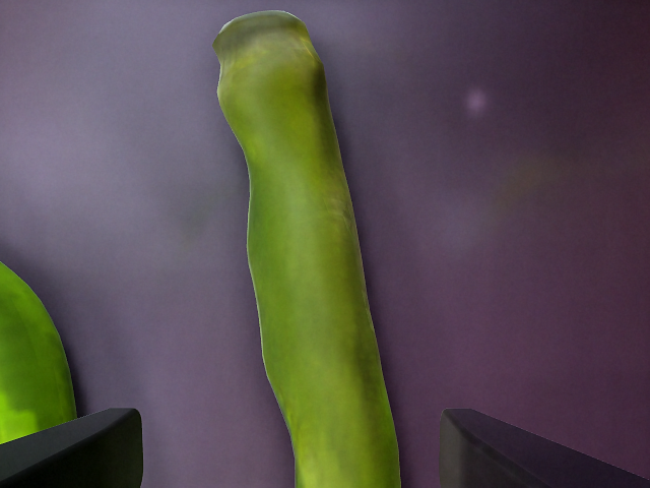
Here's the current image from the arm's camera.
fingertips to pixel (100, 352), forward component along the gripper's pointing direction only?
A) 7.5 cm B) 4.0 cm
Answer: A
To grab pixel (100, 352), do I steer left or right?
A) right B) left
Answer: B
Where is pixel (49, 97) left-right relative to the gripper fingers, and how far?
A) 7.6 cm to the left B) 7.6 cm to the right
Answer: A
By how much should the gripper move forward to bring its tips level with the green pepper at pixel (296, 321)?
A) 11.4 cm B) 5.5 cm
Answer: B
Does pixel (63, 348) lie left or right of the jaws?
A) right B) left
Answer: B
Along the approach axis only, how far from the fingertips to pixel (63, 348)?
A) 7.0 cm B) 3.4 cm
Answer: A
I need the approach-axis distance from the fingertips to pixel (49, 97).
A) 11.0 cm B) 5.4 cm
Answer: A
